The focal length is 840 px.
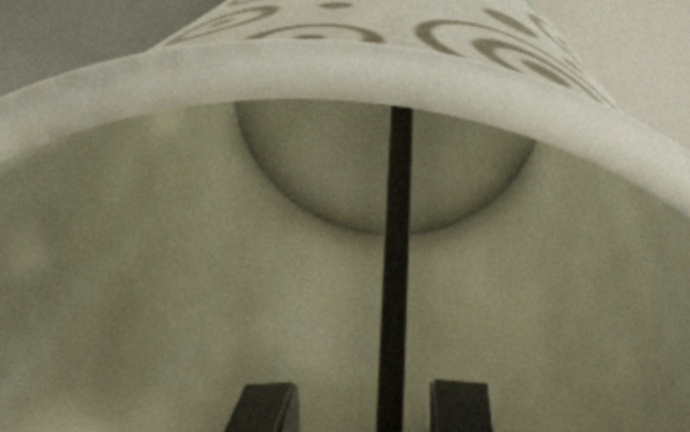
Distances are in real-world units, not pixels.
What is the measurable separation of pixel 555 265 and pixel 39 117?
10.2cm

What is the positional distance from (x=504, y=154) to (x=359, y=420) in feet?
0.195

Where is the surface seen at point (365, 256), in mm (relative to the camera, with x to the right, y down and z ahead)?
(4, 8, 167)

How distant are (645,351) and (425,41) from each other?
59 millimetres

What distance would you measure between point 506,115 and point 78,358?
0.255 feet

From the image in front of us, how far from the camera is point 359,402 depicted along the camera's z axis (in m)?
0.137

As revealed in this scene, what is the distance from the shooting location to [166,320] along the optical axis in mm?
127

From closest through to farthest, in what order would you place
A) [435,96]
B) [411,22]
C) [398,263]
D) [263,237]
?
[435,96] → [411,22] → [398,263] → [263,237]

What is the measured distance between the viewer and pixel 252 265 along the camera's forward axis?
0.497 feet

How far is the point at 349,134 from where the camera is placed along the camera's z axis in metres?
0.161

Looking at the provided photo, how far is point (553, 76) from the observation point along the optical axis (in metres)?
0.067

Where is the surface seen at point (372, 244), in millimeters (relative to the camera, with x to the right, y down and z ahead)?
(6, 6, 171)

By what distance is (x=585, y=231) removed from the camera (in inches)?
5.08

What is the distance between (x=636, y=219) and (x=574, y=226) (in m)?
0.027

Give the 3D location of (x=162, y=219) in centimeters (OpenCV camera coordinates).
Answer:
(-2.8, 0.1, 13.2)

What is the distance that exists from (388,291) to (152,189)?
0.128 ft

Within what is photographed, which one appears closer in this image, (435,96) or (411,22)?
(435,96)

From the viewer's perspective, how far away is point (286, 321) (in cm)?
14.7

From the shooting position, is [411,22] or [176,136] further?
[176,136]

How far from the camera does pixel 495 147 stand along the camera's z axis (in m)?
0.160

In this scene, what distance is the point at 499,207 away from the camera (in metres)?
0.163

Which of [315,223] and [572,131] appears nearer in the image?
[572,131]

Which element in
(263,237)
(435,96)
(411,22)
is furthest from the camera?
(263,237)
